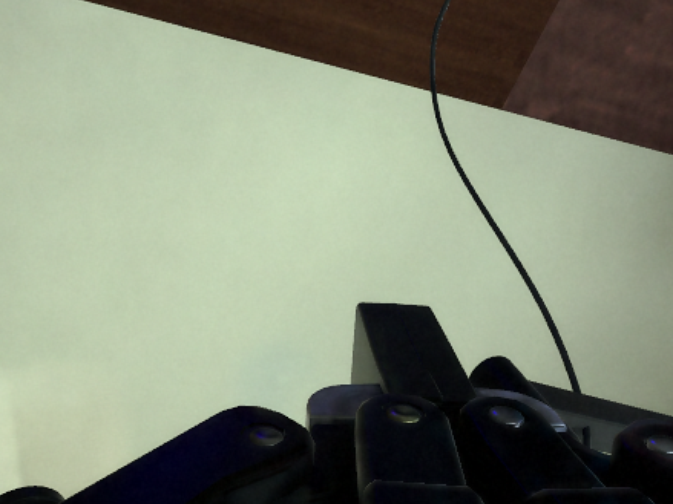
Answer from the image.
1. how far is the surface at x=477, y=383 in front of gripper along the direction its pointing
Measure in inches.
9.9 inches
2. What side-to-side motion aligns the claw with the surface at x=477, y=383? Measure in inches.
3.5 inches to the right
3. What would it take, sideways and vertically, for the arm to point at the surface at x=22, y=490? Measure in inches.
4.1 inches to the left / 5.0 inches down
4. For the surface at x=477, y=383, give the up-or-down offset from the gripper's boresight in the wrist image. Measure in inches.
5.4 inches down
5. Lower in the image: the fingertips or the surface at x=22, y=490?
the surface at x=22, y=490
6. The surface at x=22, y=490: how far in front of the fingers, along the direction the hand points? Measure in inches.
5.9 inches
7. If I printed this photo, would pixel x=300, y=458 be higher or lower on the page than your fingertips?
lower
